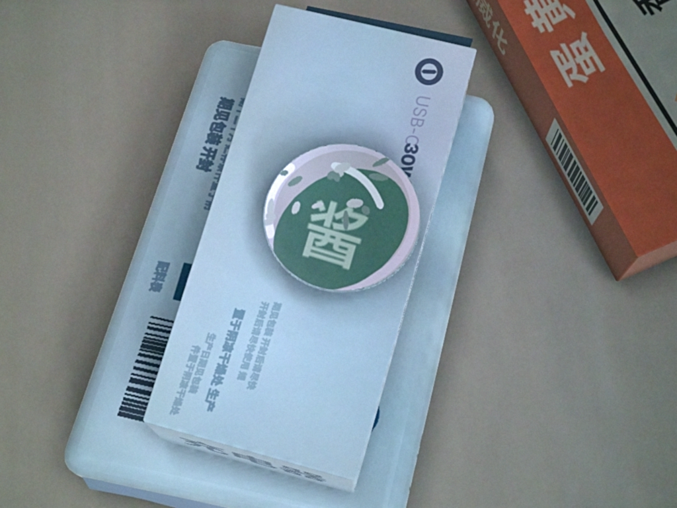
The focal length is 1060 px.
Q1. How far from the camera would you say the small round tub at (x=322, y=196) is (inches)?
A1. 11.1 inches

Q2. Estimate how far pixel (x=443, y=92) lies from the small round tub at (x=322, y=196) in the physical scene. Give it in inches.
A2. 2.2 inches

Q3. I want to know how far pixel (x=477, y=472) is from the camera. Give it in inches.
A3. 13.8 inches

